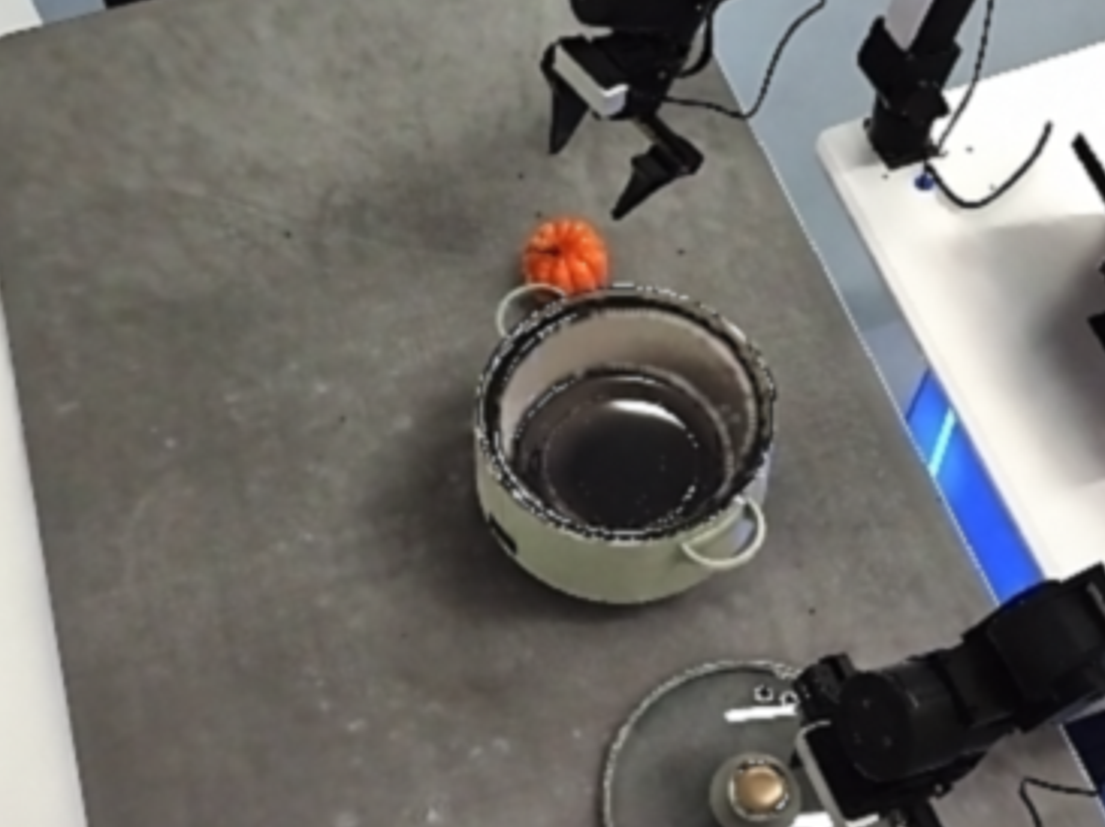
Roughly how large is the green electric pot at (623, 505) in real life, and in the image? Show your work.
Actual size ≈ 26.5 cm
Edges: (620, 603), (630, 287)
Size in the image = √((630 − 620)² + (603 − 287)²) = 316 px
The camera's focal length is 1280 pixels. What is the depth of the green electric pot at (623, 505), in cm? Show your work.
Depth = focal length × actual size ÷ size in the image = 1280 × 26.5 ÷ 316 = 107.3 cm
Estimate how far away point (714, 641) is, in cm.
107.5
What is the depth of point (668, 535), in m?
0.967
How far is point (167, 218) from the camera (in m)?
1.279
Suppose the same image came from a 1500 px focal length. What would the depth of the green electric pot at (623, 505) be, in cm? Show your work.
Depth = focal length × actual size ÷ size in the image = 1500 × 26.5 ÷ 316 = 125.8 cm
